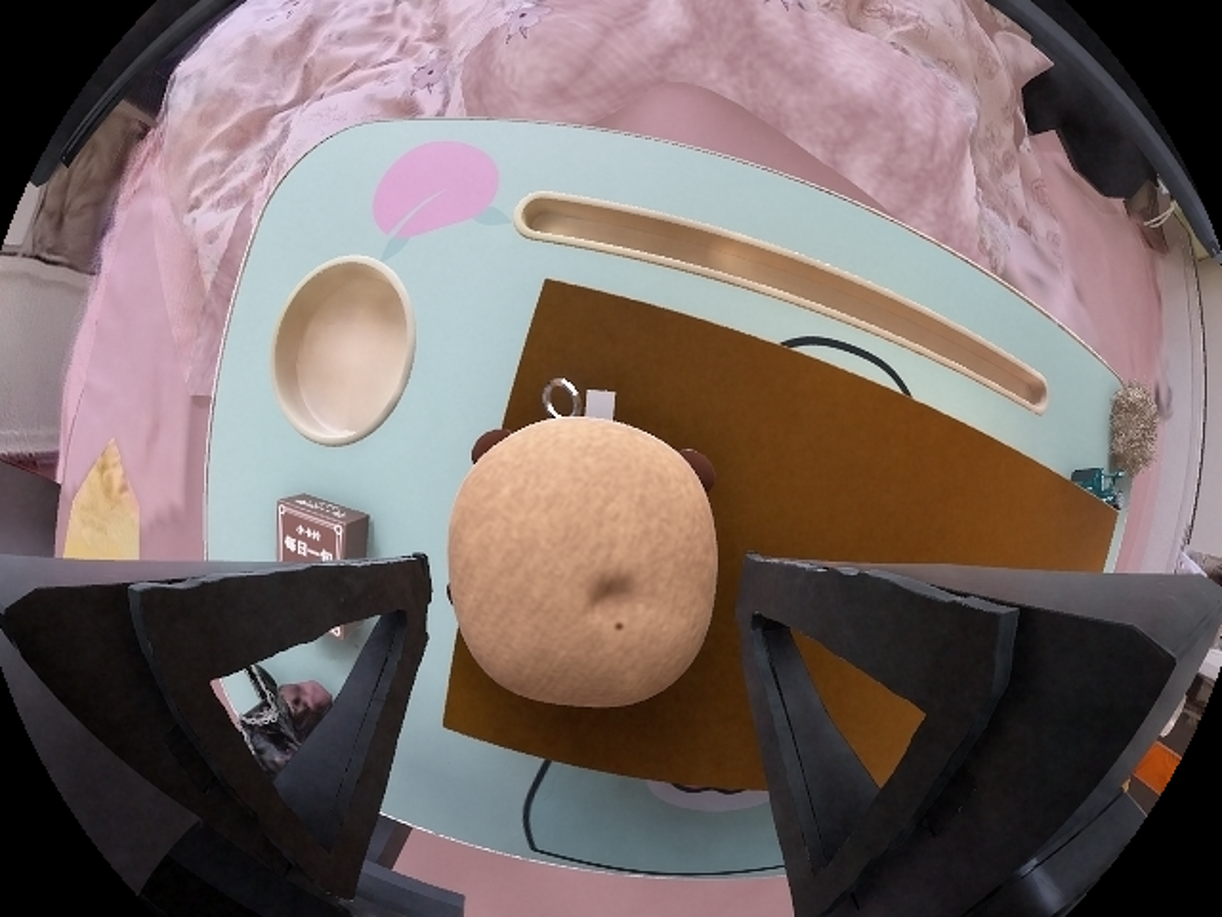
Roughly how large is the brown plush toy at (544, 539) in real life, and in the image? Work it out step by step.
True size ≈ 4.6 cm
Edges: (448, 530), (717, 557)
Size in the image = √((717 − 448)² + (557 − 530)²) = 270 px
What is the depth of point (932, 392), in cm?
16.7
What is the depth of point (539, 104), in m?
0.289
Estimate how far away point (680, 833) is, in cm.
18.6
